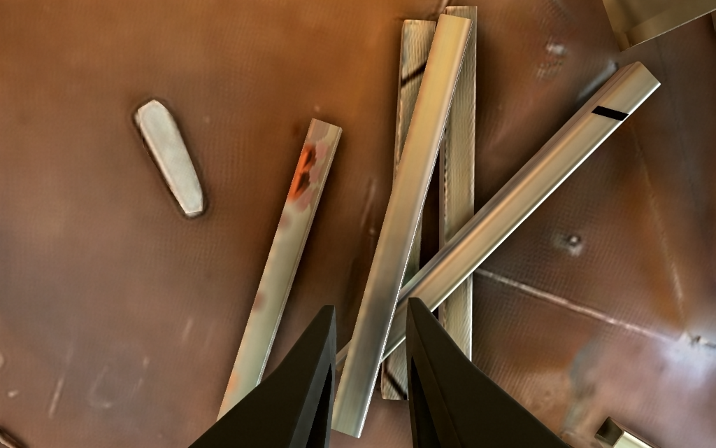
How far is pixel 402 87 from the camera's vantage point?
0.537 ft

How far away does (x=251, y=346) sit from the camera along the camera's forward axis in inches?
6.91

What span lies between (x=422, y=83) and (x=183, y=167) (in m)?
0.102

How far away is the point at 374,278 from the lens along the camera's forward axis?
15.0cm

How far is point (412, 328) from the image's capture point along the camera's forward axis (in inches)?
3.82

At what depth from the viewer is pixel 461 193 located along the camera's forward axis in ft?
0.552

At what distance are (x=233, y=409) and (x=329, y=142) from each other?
11.6 centimetres

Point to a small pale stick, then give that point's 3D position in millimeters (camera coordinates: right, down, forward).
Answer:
[159, 149], at (-82, -31, 176)

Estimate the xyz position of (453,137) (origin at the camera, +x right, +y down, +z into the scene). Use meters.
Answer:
(0.037, -0.034, 0.166)

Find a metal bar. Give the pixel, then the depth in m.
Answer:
(294, 209), 0.169 m

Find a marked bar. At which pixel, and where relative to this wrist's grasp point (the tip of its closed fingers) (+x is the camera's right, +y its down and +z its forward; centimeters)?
(526, 193), offset (5.8, -3.7, 4.1)

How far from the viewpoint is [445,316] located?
6.87 inches

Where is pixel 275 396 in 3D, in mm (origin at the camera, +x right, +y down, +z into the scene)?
(-14, 28, 71)

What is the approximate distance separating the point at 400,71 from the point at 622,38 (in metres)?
0.090

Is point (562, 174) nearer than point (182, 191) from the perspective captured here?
Yes

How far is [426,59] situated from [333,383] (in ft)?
0.396

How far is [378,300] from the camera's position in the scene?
0.150 m

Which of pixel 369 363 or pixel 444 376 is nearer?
pixel 444 376

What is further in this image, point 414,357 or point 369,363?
point 369,363

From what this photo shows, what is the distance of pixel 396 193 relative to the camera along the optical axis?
5.91 inches
